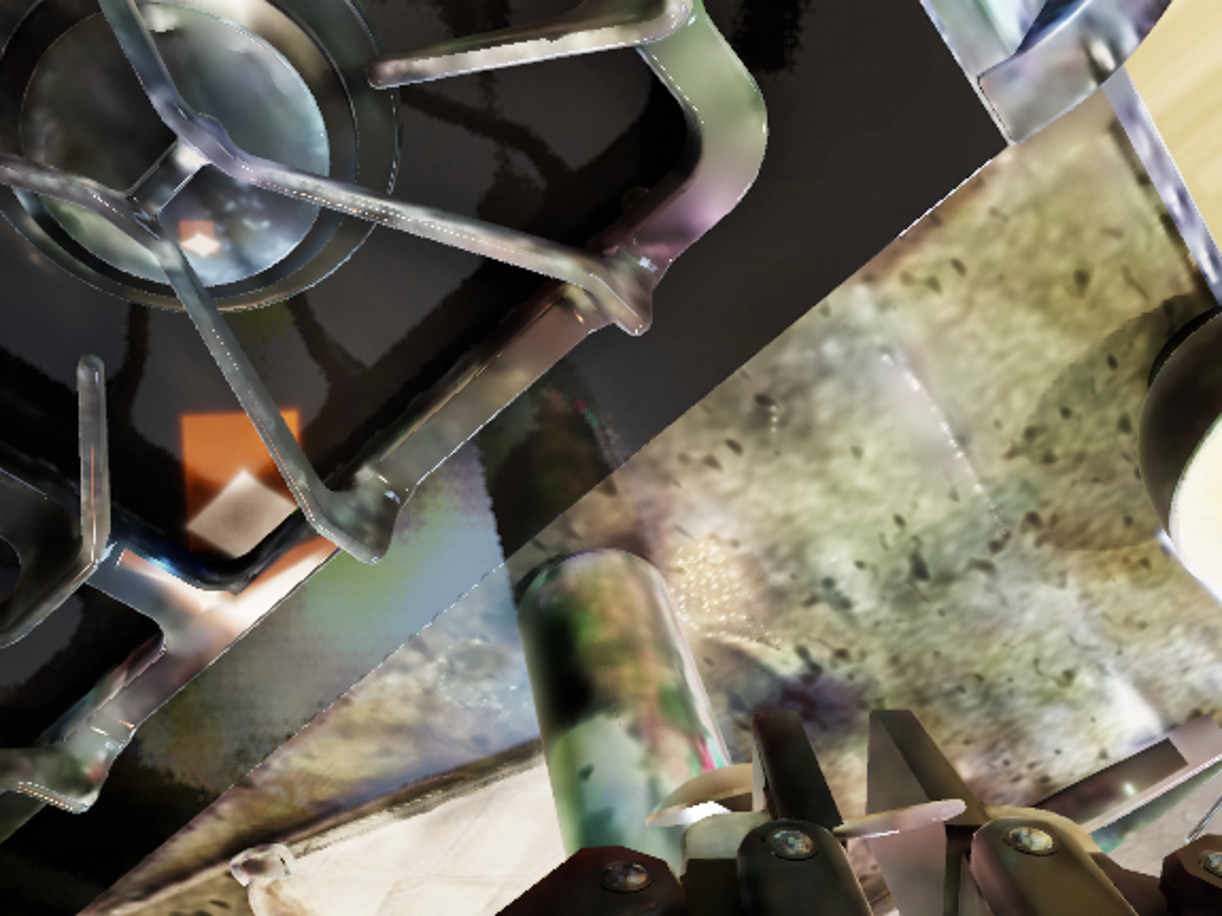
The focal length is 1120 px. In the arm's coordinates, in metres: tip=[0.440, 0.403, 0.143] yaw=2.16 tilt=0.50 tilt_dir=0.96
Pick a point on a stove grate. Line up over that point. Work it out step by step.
Stove grate: pixel (130, 570)
Spot straight below the gripper: (616, 300)
Offset right in the picture ≈ -0.143 m
Offset up in the picture ≈ -0.085 m
Picture right, in the arm's axes = (cos(yaw), sin(yaw)) = (cos(2.16), sin(2.16)) = (-0.556, 0.831)
Picture up, in the arm's axes = (-sin(yaw), cos(yaw)) = (-0.831, -0.556)
Move = offset right · picture right + offset up · picture up = -0.143 · (-0.556, 0.831) + (-0.085) · (-0.831, -0.556) = (0.150, -0.072) m
New position = tip + move = (0.440, 0.403) + (0.150, -0.072) = (0.590, 0.331) m
Distance to move = √(0.150² + (-0.072)²) = 0.166 m
Lined up before the move (within 0.02 m)? 0.166 ≥ 0.02, so no
